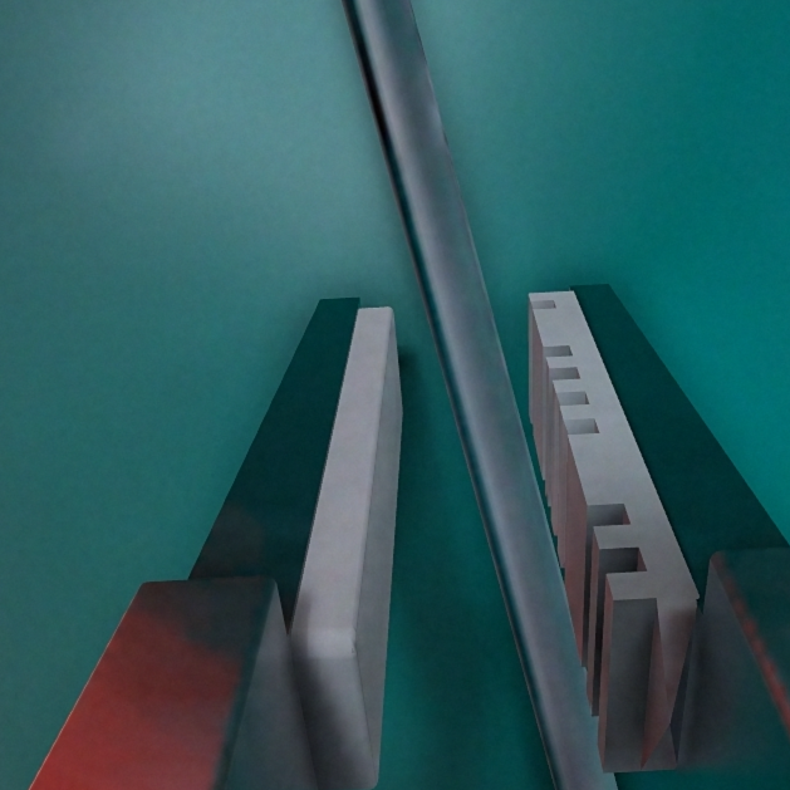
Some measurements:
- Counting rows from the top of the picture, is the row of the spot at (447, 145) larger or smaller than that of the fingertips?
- The row number is smaller for the spot at (447, 145).
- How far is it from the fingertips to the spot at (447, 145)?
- Close to 21 millimeters.
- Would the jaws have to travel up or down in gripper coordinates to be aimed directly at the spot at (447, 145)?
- The gripper should go up.
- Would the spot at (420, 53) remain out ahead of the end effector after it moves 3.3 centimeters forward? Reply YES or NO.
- NO
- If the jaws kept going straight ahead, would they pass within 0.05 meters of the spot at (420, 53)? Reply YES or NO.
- YES
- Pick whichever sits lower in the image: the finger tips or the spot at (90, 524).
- The spot at (90, 524) is lower in the image.
